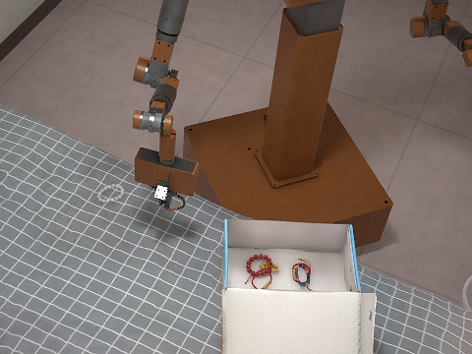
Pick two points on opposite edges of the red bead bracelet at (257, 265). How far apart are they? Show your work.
Real size ≈ 6.9 cm
Edges: (247, 265), (272, 265)
Size in pixels = 272 − 247 = 25 px
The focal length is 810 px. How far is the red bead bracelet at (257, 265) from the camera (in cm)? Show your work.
Distance = focal length × real size ÷ size in pixels = 810 × 6.9 ÷ 25 = 223.6 cm
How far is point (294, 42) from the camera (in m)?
2.301
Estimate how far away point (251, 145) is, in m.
2.847
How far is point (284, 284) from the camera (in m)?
2.164
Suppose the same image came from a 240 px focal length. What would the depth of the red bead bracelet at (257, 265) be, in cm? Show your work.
Distance = focal length × real size ÷ size in pixels = 240 × 6.9 ÷ 25 = 66.2 cm
